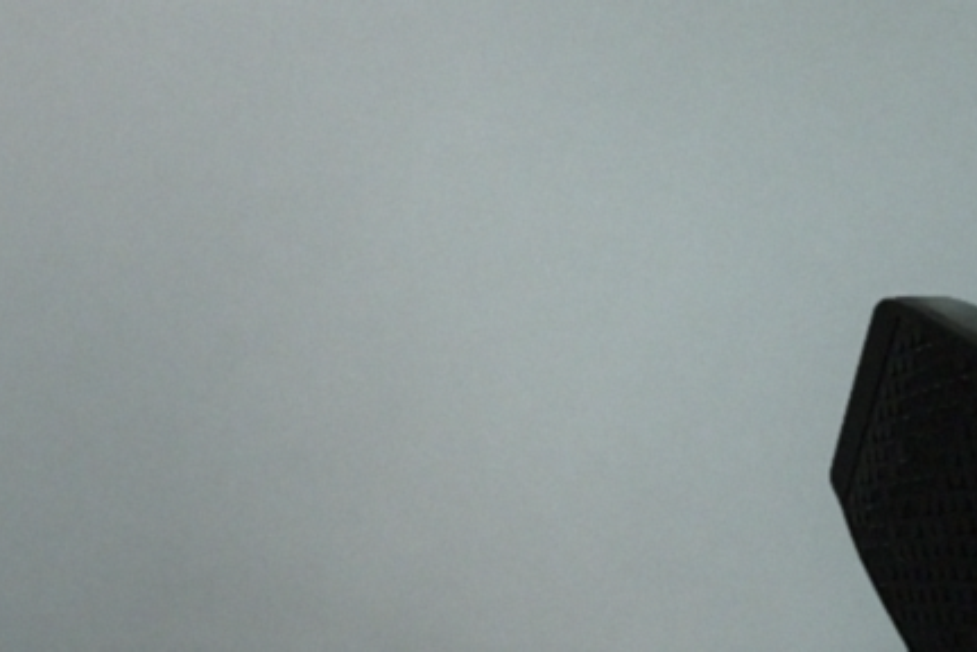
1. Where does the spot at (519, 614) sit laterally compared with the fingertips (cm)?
Right 2.0 centimetres
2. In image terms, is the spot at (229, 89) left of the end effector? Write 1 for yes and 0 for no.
1
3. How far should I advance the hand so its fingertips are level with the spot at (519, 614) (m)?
Roughly 0.054 metres
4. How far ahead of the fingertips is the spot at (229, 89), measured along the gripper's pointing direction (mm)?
Roughly 136 millimetres
